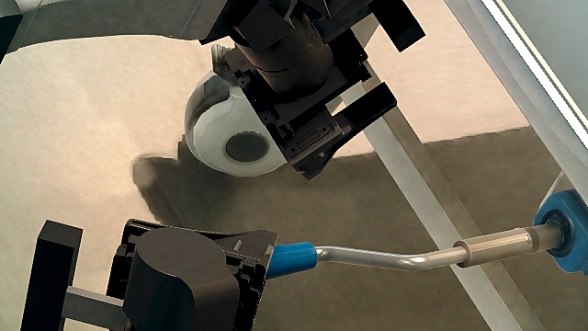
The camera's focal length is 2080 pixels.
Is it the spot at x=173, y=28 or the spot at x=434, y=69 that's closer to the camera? That's the spot at x=173, y=28.
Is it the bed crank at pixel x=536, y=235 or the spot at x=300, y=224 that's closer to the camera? That's the bed crank at pixel x=536, y=235.
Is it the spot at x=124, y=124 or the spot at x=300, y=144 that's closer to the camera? That's the spot at x=300, y=144.
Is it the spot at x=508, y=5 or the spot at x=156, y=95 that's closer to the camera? That's the spot at x=508, y=5.
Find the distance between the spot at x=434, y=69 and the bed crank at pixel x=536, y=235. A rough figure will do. roughly 81 centimeters
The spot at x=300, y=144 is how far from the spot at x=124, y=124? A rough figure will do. It comes to 40 centimeters.
